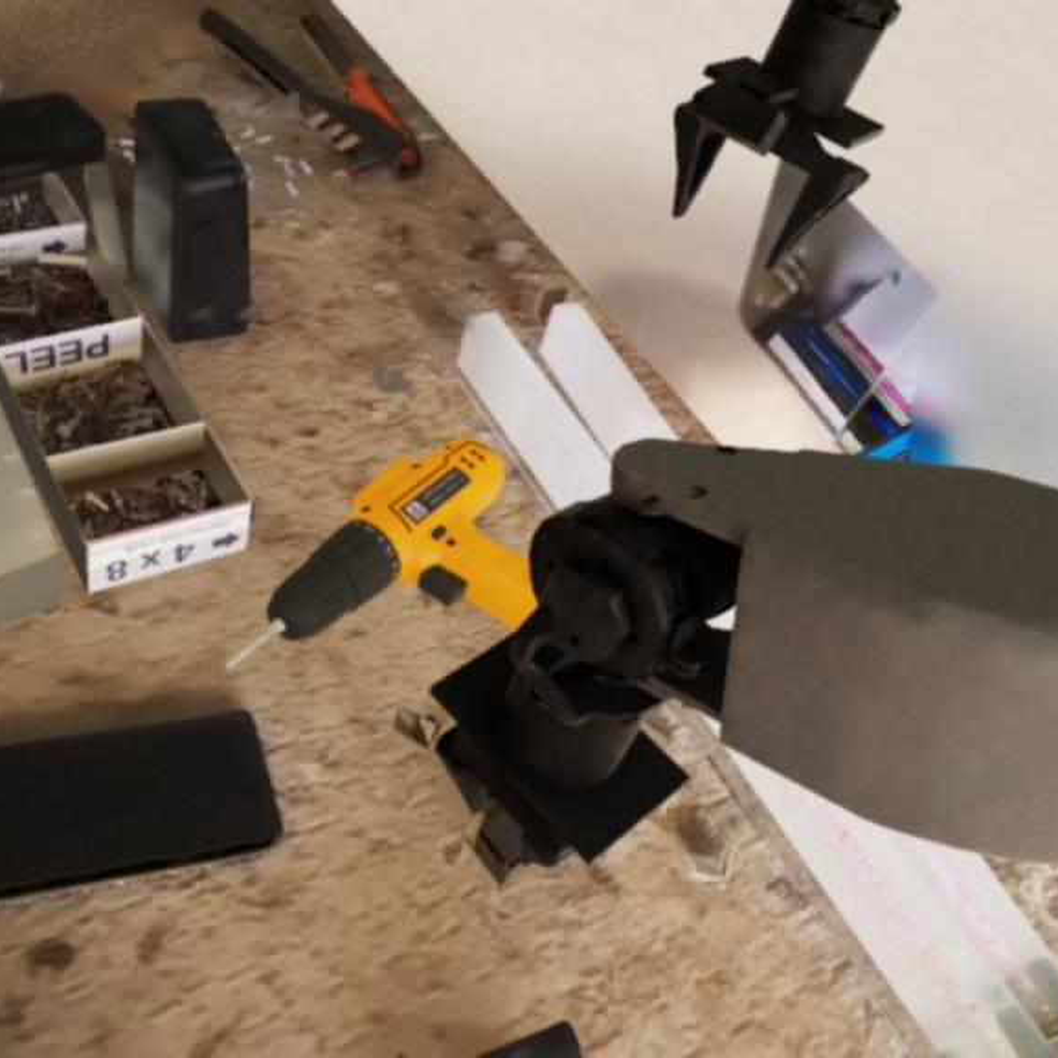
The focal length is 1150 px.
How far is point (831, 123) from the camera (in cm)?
69.1
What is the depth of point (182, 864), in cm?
55.4
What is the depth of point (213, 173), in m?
0.719
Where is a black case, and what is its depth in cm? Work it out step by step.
Location: (188, 278)
Edges: (191, 97), (191, 341)
Size in the image = 341 − 97 = 244 px
True size ≈ 16.0 cm
Depth = focal length × true size ÷ size in the image = 1150 × 16.0 ÷ 244 = 75.4 cm
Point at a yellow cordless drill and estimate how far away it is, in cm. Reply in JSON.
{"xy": [436, 507], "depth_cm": 68.7}
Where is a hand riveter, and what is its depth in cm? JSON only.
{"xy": [335, 118], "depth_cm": 101.5}
